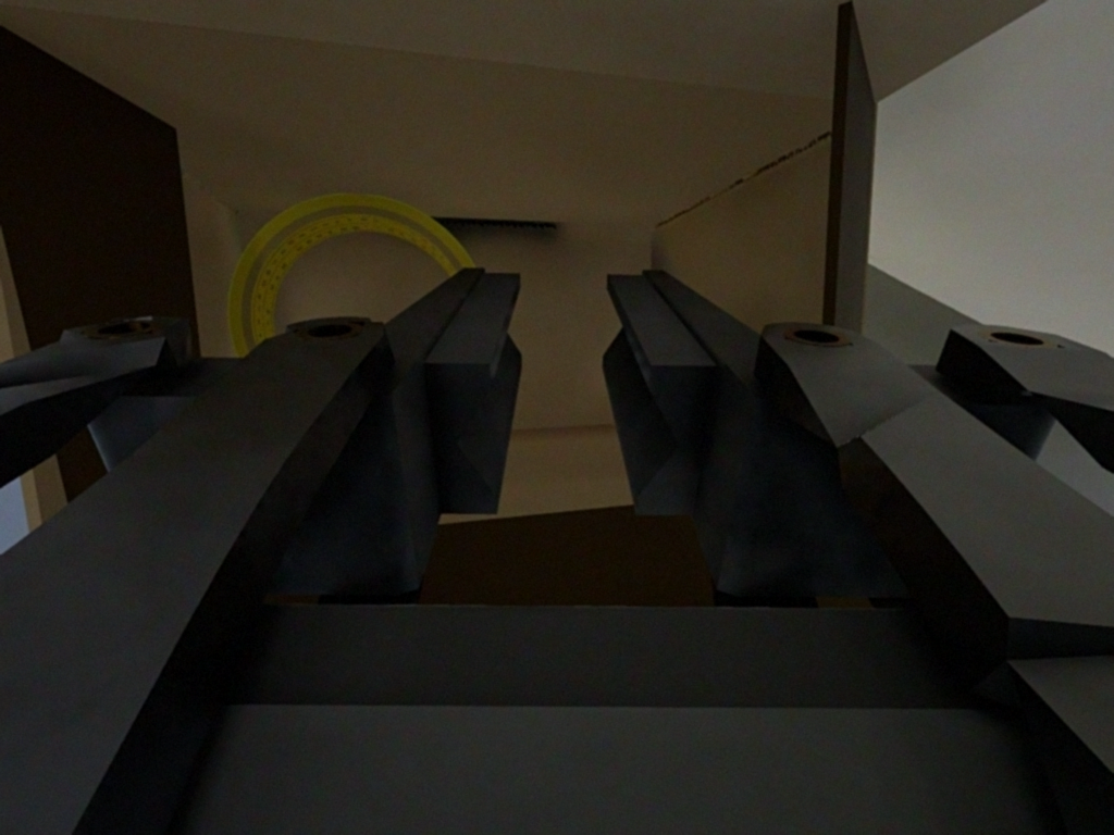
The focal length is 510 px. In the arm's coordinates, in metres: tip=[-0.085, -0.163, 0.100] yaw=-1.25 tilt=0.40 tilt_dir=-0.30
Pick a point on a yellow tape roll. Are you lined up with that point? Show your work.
Yellow tape roll: pixel (257, 261)
Where the gripper would land: (487, 338)
Gap right in the picture: about -0.089 m
Gap up in the picture: about 0.026 m
Picture right, in the arm's axes = (cos(yaw), sin(yaw)) = (cos(-1.25), sin(-1.25)) = (0.315, -0.949)
Picture up, in the arm's axes = (-sin(yaw), cos(yaw)) = (0.949, 0.315)
Move = gap right * picture right + gap up * picture up = -0.089 * (0.315, -0.949) + 0.026 * (0.949, 0.315) = (-0.003, 0.093) m
Goal = tip + move = (-0.085, -0.163) + (-0.003, 0.093) = (-0.088, -0.070) m
Length of the move = sqrt((-0.003)^2 + 0.093^2) = 0.093 m
Lined up (within 0.02 m)? 0.093 >= 0.02, so no
